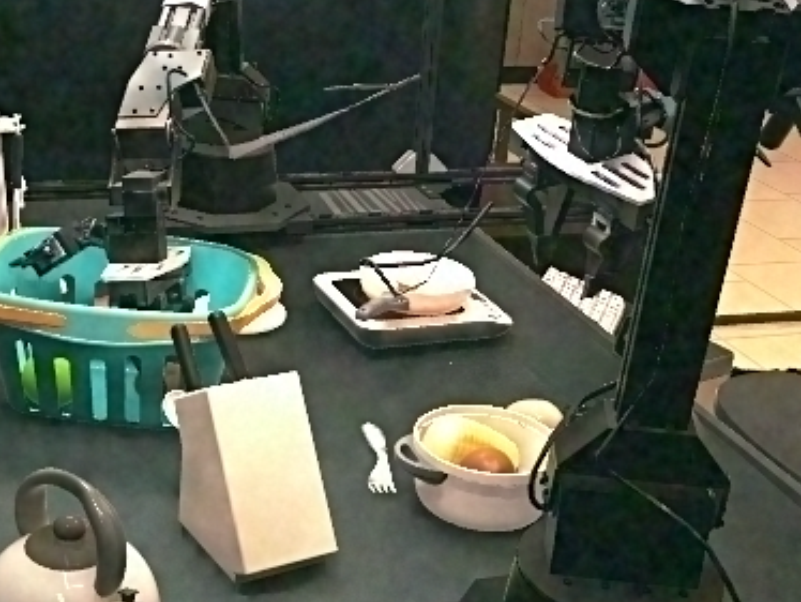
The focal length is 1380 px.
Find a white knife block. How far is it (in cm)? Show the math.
Pixel: (266, 442)
Edge pixels: (224, 385), (267, 576)
Size in the image = √((267 - 224)² + (576 - 385)²) = 196 px
Real size ≈ 14.1 cm
Depth = focal length · real size / size in the image = 1380 · 14.1 / 196 = 99.3 cm
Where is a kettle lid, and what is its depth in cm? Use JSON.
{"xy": [71, 543], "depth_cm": 89.2}
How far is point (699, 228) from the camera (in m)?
0.72
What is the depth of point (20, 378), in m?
1.20
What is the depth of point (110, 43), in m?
1.79
